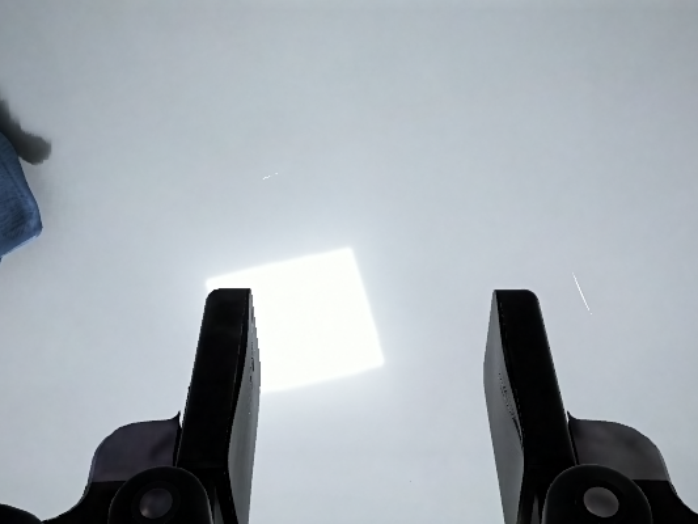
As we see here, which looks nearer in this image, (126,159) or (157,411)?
(126,159)

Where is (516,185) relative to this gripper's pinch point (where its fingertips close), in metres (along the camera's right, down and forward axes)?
(0.056, -0.037, 0.164)

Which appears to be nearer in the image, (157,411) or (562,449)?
(562,449)

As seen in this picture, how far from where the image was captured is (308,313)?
13.37 inches

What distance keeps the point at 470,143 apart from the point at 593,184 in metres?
0.05

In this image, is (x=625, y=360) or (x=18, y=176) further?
(x=625, y=360)

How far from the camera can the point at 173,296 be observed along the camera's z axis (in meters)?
0.33

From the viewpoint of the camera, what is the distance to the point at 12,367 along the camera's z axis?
0.35 meters

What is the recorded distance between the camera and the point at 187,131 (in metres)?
0.30

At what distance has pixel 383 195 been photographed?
313 mm

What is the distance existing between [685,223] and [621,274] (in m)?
0.03

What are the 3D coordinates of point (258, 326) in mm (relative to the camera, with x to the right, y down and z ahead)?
(-36, 26, 342)

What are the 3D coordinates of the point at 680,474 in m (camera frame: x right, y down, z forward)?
(0.149, 0.096, 0.390)

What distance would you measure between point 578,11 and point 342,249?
4.61 inches

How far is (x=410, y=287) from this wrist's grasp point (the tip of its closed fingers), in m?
0.19

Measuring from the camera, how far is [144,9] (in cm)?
27.7

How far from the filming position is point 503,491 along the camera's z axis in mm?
131

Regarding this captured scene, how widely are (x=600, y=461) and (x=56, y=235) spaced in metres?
0.25

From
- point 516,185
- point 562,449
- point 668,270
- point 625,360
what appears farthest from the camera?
point 625,360

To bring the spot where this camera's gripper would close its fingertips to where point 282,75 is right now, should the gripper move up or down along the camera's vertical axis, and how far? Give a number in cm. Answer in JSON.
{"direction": "up", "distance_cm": 7.2}

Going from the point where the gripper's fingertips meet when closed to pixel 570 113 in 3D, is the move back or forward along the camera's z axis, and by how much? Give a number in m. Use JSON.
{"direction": "forward", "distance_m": 0.150}

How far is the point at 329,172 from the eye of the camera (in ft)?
1.01

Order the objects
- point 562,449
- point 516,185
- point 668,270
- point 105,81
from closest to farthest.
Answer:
1. point 562,449
2. point 105,81
3. point 516,185
4. point 668,270

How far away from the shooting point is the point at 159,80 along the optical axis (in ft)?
0.95

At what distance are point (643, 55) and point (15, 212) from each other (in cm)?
21.5

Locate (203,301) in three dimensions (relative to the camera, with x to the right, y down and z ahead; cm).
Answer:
(-5.6, 1.5, 33.6)

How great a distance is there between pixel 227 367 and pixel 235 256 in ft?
0.66
